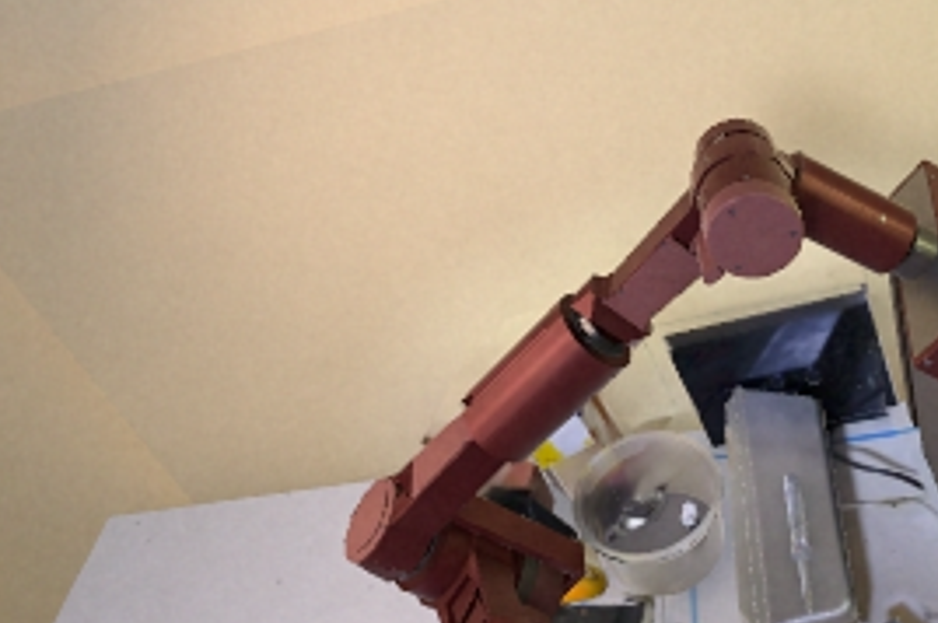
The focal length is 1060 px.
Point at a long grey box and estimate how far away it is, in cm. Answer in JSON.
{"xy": [764, 442], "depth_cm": 102.3}
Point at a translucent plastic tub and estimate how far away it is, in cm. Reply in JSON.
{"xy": [649, 456], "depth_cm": 108.9}
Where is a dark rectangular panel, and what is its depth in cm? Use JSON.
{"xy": [789, 344], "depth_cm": 106.0}
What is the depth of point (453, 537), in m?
0.741
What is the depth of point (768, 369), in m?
1.079
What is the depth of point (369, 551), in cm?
71.9
